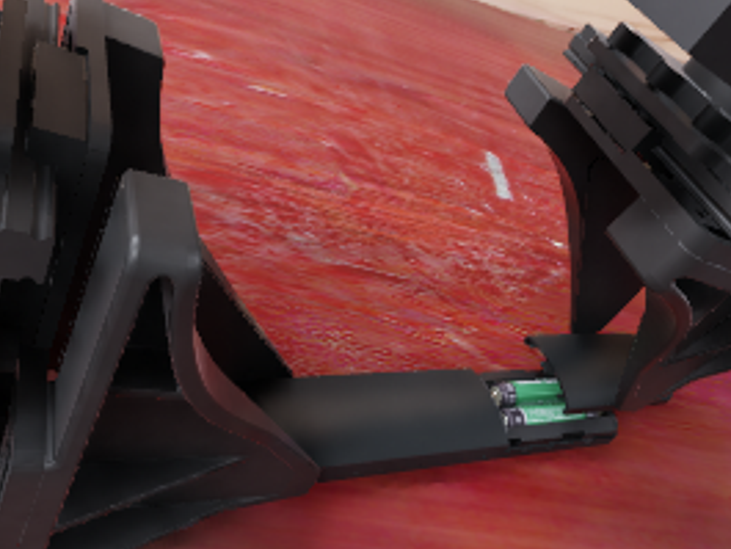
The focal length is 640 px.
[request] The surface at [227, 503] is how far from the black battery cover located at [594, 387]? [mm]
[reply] 139
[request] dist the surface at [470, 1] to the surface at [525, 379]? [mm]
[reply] 549
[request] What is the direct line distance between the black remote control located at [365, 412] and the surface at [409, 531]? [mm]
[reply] 40
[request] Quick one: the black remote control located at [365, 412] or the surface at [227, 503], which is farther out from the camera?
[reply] black remote control located at [365, 412]
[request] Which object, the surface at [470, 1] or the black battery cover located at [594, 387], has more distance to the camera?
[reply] surface at [470, 1]
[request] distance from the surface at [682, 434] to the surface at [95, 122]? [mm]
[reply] 256
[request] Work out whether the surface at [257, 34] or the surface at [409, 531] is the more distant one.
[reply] surface at [257, 34]
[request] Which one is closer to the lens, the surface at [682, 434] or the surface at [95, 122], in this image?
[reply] surface at [95, 122]
